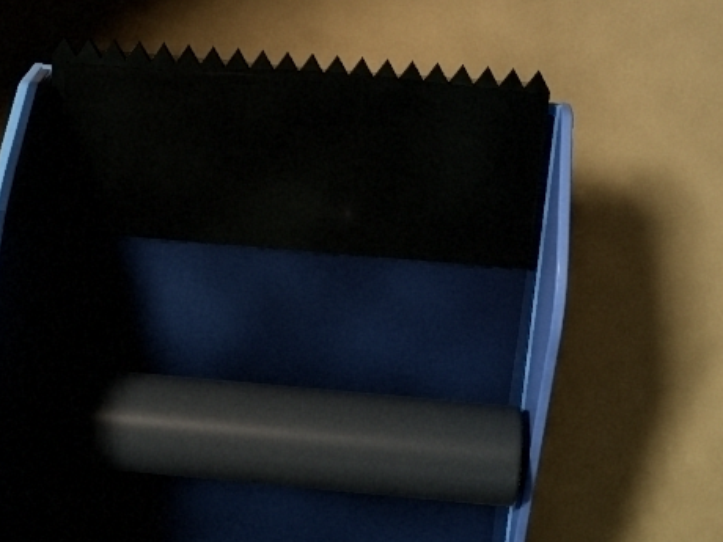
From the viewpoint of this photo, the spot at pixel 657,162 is 21 centimeters away.
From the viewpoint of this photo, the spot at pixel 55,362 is 18 centimeters away.
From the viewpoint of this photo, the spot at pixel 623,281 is 21 centimeters away.
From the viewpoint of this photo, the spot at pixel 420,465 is 17 centimeters away.
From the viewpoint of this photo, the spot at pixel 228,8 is 20 centimeters away.
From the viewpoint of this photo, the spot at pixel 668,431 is 22 centimeters away.
